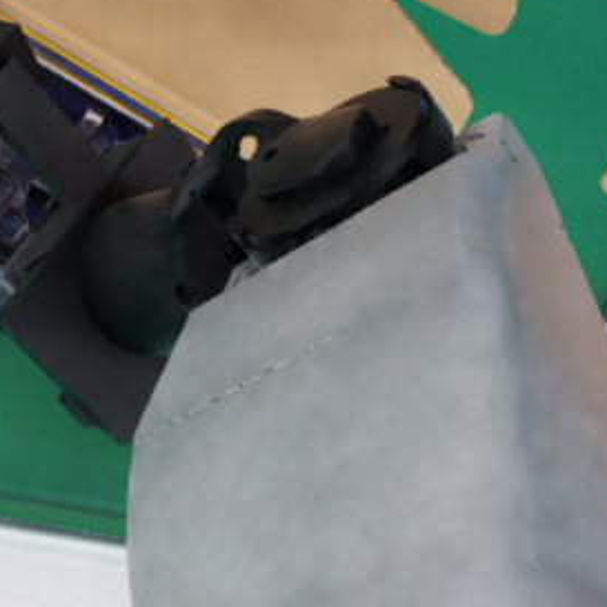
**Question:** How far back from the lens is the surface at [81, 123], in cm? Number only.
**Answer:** 55.7

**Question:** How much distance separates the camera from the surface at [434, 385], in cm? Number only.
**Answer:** 21.3

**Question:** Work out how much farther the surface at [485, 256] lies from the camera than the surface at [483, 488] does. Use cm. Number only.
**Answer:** 3.8

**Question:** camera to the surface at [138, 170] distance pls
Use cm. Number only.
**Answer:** 44.0

